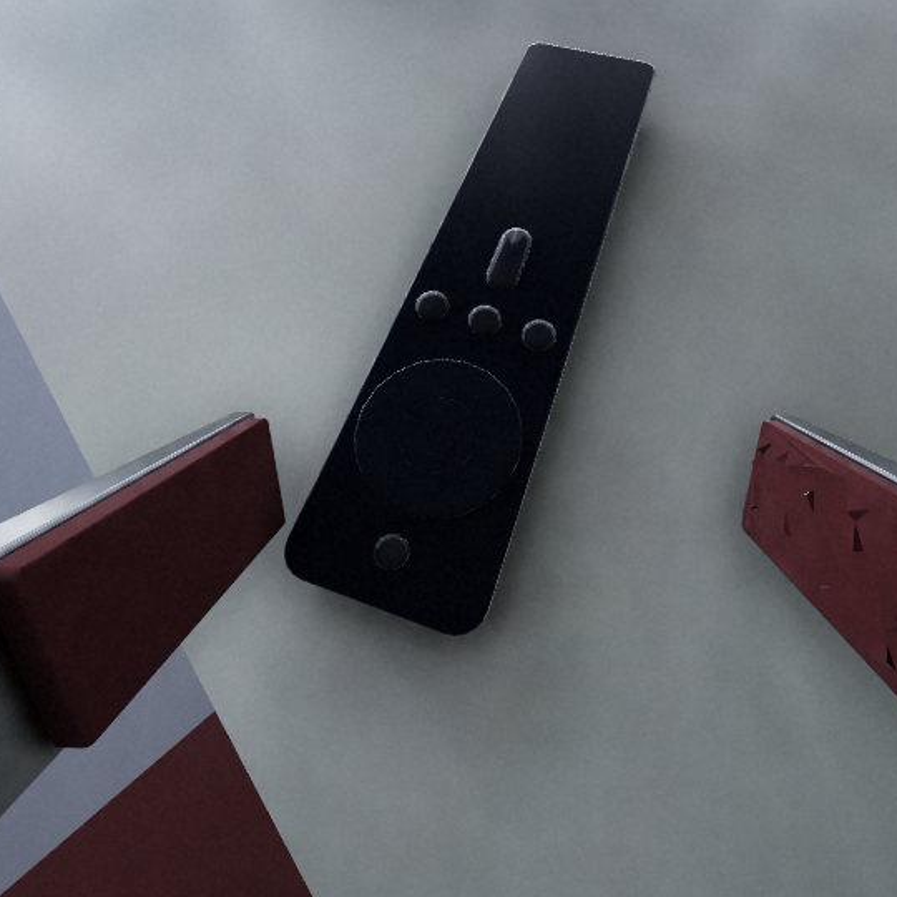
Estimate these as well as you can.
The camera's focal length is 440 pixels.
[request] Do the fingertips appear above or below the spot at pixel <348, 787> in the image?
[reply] Above
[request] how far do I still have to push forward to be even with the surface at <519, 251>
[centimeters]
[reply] 2.9 cm
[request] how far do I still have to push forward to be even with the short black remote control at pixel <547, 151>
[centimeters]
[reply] 5.1 cm
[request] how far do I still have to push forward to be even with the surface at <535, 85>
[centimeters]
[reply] 6.7 cm
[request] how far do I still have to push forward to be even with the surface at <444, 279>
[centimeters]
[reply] 2.6 cm
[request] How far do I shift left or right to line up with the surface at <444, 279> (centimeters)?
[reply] 1.4 cm left
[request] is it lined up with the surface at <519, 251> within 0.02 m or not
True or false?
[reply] False
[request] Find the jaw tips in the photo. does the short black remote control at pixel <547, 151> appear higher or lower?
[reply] Higher
